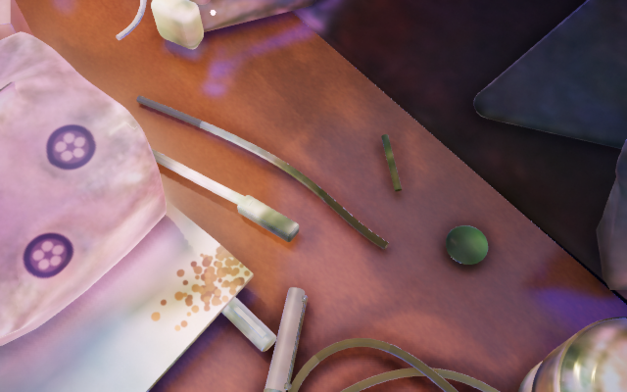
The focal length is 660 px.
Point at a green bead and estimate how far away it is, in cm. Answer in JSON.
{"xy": [470, 240], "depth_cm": 33.5}
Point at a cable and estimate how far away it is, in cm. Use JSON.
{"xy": [403, 356], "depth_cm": 30.2}
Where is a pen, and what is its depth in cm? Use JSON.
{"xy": [293, 316], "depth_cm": 31.4}
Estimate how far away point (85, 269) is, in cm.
29.2
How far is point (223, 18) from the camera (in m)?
0.407
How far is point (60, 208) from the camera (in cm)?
27.4
